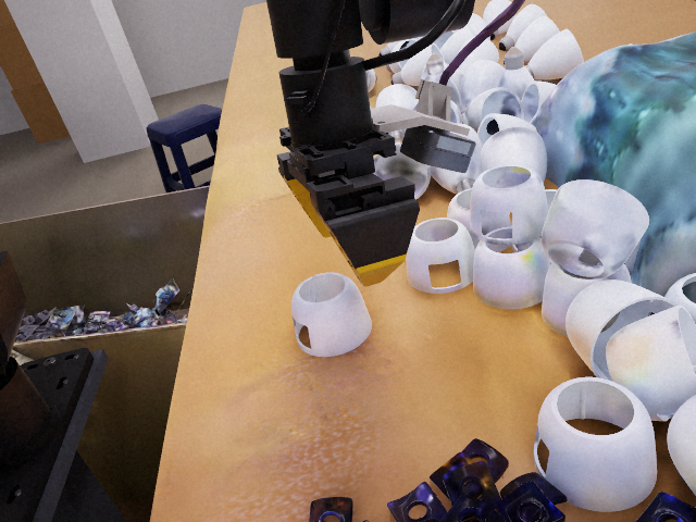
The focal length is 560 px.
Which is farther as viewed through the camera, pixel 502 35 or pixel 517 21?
pixel 502 35

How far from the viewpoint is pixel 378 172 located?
2.241ft

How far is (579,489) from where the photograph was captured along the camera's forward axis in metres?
0.307

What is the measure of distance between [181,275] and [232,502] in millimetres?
704

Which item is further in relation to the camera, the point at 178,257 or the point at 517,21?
the point at 517,21

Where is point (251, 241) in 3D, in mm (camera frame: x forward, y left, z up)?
(663, 114, 22)

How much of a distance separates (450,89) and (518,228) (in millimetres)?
124

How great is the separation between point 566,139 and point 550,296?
9.40 inches

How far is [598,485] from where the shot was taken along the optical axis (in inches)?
11.79

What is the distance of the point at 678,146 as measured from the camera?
1.406 feet

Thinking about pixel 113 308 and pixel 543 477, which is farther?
pixel 113 308

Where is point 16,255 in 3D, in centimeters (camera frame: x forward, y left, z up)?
(101.5, 59.9, 1.1)

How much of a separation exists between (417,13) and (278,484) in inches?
12.32

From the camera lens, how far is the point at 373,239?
352 mm

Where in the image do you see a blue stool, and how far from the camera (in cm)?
(171, 131), 221.1 cm

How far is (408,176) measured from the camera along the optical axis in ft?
2.303

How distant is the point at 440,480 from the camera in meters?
0.337

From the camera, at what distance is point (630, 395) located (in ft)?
1.025

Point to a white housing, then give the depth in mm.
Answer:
(337, 320), 449 mm
